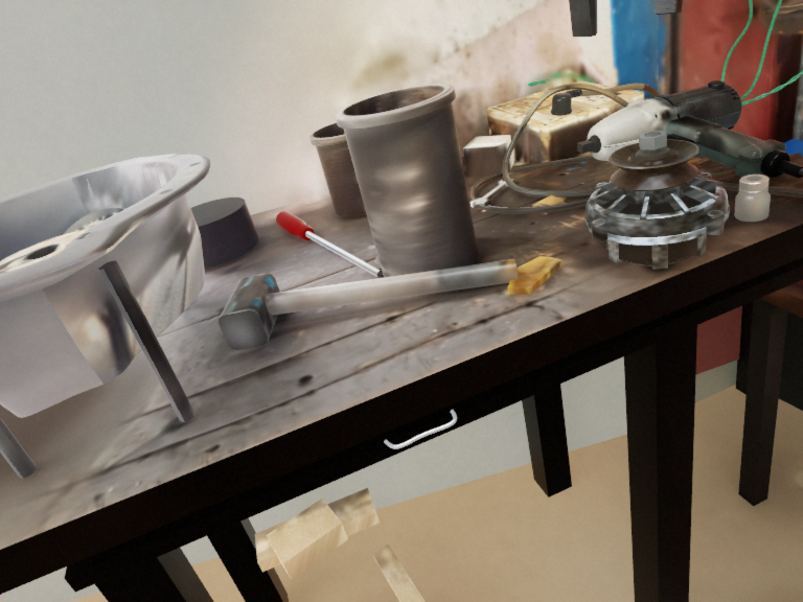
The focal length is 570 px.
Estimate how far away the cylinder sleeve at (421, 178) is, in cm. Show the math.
Physical size ≈ 10.8 cm
Edge pixels: (359, 187), (464, 172)
Size in the image = √((464 - 359)² + (187 - 172)²) = 106 px
Distance from the camera = focal length × physical size / size in the image = 570 × 10.8 / 106 = 58.1 cm
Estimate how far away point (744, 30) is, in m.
0.972
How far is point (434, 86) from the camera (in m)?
0.594
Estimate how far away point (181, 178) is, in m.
0.500
